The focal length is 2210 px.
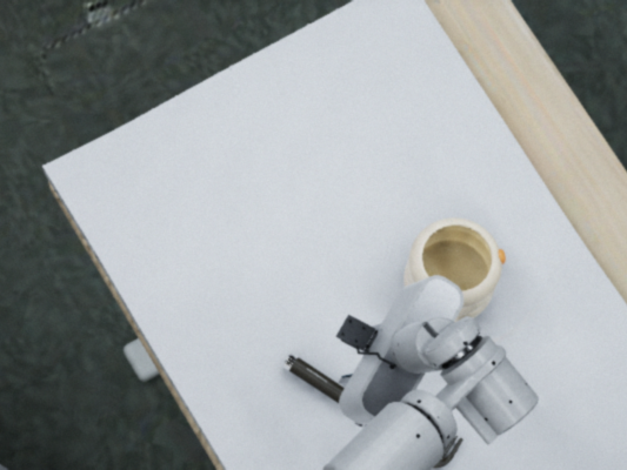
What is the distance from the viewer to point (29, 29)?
10.837 feet

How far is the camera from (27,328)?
315.4cm

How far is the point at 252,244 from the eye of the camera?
2544 millimetres

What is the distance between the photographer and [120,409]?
3.122 m

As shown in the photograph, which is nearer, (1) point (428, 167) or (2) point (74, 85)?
(1) point (428, 167)

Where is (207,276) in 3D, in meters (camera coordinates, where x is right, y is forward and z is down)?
(-0.121, 2.528, 0.048)

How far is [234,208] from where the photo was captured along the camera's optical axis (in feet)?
8.389

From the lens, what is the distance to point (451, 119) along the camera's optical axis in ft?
8.555

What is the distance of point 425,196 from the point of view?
2.573 meters

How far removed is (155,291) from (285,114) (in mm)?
266

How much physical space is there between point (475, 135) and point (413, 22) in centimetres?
16.0

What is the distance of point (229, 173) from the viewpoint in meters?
2.570

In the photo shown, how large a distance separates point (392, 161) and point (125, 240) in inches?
12.81

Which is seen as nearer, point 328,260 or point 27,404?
point 328,260

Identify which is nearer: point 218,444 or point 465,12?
point 218,444

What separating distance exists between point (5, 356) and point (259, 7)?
65.6cm

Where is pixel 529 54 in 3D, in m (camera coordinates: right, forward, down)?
(0.261, 2.663, -0.218)
